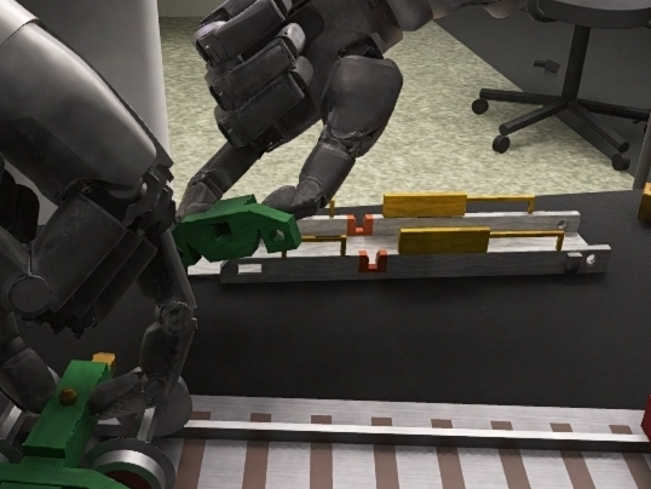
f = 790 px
estimated depth of the deck at (402,249) (centimetres):
50
estimated depth of the spot at pixel (599,263) (centimetres):
52
estimated depth of the spot at pixel (336,363) (centimetres):
43
